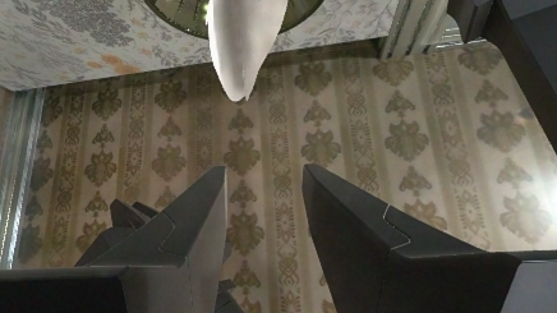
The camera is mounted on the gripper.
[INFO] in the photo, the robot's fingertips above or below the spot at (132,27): below
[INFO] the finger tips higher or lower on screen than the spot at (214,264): higher
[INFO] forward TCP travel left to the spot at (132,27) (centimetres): 41.9
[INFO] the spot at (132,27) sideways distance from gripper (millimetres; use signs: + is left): 159
